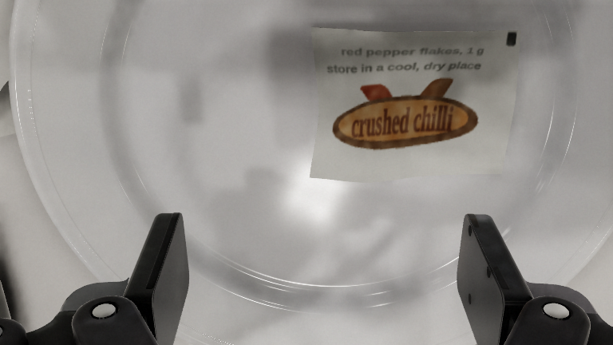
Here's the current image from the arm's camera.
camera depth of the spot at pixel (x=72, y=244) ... 21.4 cm
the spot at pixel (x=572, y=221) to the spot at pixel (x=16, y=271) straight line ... 18.6 cm
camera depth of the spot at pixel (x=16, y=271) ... 23.1 cm
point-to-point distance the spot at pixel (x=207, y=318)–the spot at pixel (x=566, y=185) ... 12.5 cm
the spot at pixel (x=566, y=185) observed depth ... 20.9 cm
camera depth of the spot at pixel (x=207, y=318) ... 22.8 cm
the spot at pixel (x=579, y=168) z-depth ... 20.6 cm
